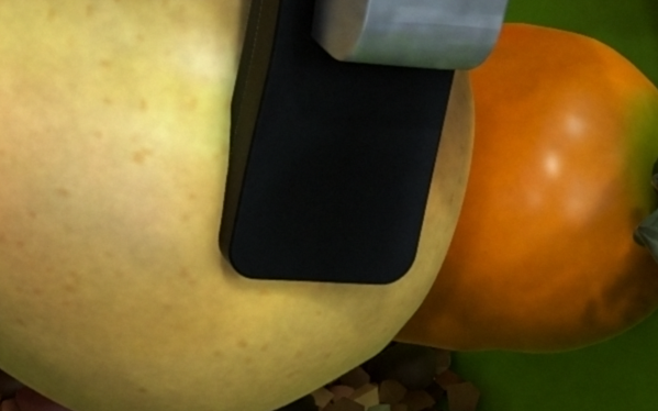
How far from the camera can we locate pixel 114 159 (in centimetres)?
36.7

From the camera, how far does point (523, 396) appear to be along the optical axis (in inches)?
19.78

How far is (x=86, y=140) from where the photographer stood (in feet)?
1.20

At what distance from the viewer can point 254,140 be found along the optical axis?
0.36 metres

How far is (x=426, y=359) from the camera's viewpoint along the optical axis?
0.51 m

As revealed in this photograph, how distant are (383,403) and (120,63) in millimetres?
143

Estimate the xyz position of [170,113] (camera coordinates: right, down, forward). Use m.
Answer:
(-0.016, -0.009, 0.367)

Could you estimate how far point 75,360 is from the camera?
38.0 centimetres

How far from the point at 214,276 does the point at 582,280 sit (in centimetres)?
7.6

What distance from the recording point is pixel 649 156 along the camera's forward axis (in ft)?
1.43

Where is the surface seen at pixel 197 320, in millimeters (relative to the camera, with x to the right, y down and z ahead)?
(-14, 12, 373)

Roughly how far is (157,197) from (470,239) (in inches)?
2.90

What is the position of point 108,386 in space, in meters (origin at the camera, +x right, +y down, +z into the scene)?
(-0.023, 0.019, 0.382)

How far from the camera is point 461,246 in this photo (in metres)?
0.43

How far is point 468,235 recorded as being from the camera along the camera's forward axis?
432 millimetres

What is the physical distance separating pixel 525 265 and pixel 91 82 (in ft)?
0.27
